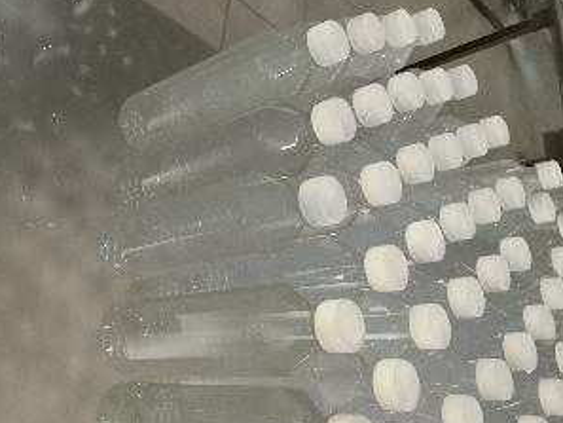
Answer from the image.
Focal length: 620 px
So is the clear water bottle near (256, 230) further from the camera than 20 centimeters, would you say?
yes

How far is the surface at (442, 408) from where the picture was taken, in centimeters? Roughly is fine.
47

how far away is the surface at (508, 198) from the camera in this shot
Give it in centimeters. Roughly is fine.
62

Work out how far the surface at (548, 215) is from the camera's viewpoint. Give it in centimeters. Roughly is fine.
68

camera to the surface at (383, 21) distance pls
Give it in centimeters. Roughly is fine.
52

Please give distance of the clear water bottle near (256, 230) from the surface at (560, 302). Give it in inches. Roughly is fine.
15

